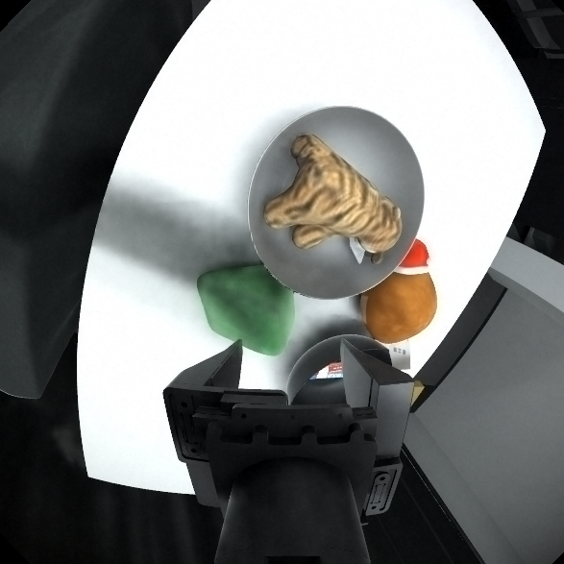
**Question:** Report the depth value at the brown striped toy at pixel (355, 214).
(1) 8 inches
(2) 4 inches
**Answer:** 1

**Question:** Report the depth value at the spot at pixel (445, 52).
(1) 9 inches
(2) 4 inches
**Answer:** 1

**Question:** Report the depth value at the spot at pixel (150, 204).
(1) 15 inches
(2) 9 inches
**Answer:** 2

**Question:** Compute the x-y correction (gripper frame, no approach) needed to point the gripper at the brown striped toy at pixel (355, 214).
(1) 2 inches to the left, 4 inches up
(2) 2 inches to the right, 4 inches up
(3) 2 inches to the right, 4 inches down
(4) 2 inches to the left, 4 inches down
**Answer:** 2

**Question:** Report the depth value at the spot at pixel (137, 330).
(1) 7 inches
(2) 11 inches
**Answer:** 2

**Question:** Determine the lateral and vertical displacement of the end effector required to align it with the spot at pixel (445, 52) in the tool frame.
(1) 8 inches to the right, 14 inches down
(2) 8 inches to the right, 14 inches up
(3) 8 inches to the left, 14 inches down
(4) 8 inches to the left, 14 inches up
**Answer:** 2

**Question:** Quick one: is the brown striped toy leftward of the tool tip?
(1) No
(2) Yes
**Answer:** 1

